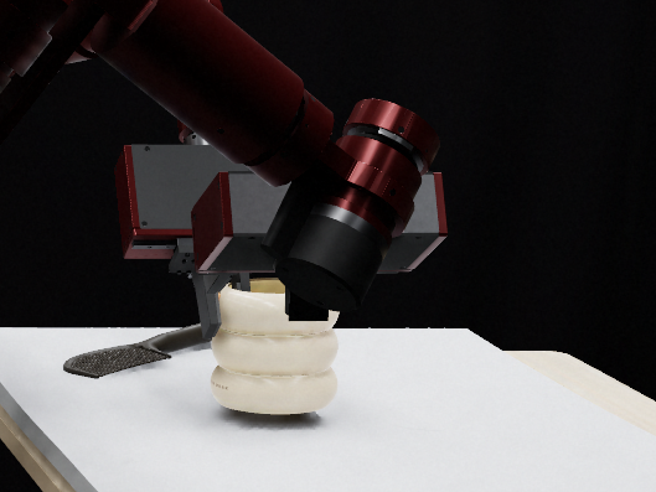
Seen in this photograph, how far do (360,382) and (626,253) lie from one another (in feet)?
4.119

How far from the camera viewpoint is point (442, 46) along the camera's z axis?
3816 mm

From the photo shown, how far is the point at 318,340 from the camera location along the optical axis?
8.279 feet

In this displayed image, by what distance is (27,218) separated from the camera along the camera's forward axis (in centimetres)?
368.8

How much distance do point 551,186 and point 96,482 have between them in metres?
1.670

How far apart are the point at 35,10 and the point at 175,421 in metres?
0.845

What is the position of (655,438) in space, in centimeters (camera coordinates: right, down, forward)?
(26.6, 15.6, 254.9)

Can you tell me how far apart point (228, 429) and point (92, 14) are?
79.5cm

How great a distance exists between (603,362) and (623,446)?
4.638 feet

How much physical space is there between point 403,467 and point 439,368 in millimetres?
421

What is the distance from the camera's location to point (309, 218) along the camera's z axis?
1.849m

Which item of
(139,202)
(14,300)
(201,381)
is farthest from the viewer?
(14,300)

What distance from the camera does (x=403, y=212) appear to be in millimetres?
1862

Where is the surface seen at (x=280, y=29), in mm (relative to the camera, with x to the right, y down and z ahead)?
(-56, -259, 3745)

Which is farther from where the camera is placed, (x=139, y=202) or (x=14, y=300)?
(x=14, y=300)

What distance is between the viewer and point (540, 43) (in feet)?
12.723

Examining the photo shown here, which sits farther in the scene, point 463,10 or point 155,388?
point 463,10

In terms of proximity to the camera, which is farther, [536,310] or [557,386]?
[536,310]

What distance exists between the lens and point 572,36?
3891mm

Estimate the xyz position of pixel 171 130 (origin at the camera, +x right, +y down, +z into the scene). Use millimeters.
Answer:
(-185, -137, 3727)

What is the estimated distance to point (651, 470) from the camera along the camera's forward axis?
7.959 ft

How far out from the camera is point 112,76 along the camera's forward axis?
12.092 ft

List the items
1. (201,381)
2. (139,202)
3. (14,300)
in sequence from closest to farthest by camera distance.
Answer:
(139,202) < (201,381) < (14,300)
